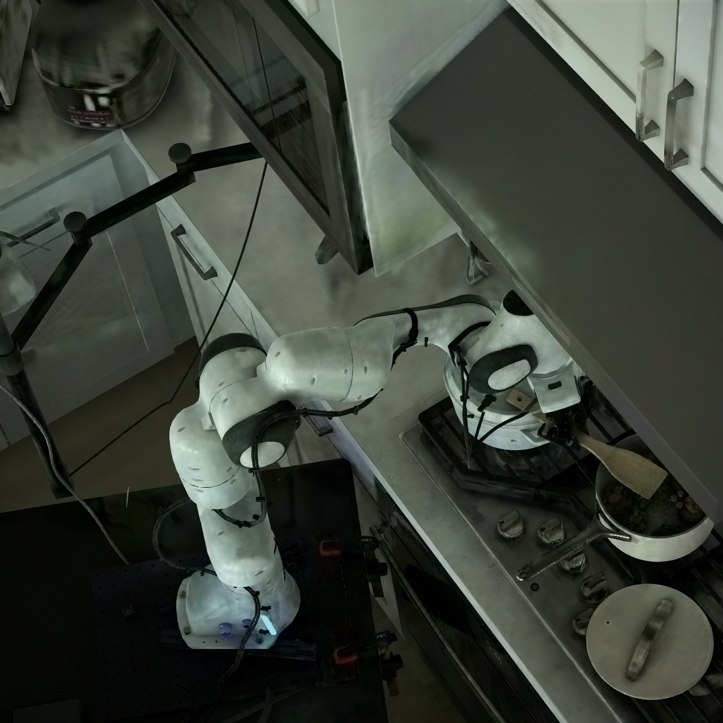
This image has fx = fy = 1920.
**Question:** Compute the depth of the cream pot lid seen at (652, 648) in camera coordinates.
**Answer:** Around 3.08 m

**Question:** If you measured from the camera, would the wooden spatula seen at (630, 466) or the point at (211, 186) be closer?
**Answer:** The wooden spatula seen at (630, 466)

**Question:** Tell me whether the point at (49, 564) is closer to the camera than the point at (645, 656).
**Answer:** No

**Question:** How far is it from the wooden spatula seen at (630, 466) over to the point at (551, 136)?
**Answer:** Around 0.75 m

